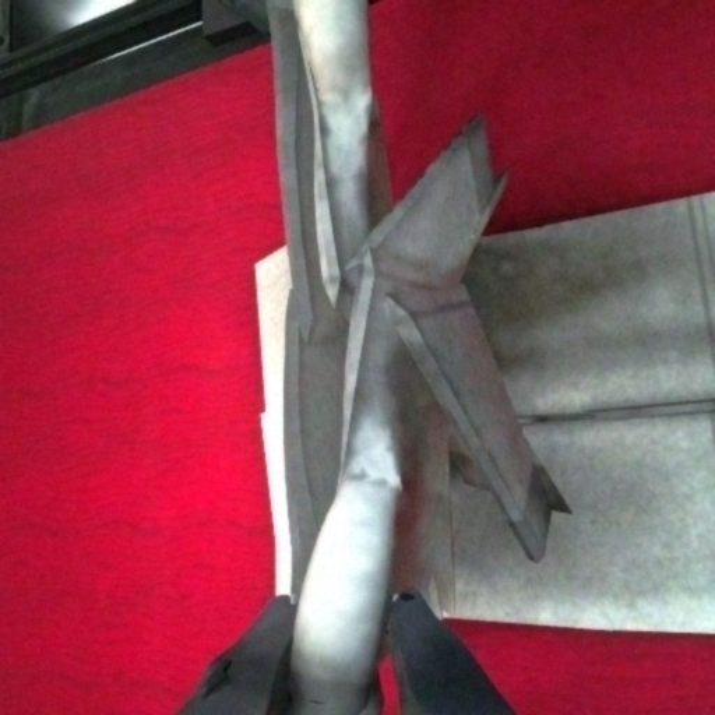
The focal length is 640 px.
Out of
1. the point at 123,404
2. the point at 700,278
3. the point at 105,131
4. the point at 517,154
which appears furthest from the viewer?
the point at 105,131

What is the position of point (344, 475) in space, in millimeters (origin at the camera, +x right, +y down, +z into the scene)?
(-2, 21, 115)

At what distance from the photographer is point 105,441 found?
35.4 cm

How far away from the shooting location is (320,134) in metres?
0.124

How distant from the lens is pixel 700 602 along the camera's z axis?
8.99 inches

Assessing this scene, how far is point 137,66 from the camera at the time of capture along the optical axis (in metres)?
0.488

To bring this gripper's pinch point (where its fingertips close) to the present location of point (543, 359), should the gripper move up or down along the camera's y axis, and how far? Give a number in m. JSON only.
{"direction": "up", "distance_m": 0.040}

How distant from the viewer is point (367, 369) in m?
0.127

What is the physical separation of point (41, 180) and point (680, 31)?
0.356 m

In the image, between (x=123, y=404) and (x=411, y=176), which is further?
(x=123, y=404)

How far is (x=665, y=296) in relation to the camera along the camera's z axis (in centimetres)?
24.3

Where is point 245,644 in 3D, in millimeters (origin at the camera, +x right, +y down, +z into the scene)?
(-17, 43, 94)

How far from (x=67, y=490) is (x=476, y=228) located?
28.9 cm

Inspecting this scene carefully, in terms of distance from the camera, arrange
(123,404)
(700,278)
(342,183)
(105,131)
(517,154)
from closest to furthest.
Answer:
(342,183) → (700,278) → (517,154) → (123,404) → (105,131)

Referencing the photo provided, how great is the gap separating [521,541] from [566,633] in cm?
12.4

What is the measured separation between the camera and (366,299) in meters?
0.130

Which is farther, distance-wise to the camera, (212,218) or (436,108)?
(212,218)

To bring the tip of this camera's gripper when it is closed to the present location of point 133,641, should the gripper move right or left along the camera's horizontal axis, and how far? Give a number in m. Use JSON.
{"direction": "left", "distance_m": 0.115}

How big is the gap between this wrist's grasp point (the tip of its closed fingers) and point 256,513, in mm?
213

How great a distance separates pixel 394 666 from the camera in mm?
103

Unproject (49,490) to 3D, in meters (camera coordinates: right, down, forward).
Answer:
(-0.177, 0.077, 0.366)

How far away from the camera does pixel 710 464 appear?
0.759 feet

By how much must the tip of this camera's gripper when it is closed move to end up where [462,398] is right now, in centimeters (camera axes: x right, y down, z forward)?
(2.6, -3.2, 3.8)

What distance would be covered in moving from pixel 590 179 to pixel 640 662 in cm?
19.2

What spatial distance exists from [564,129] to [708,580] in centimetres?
18.7

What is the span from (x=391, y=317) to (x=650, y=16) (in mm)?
216
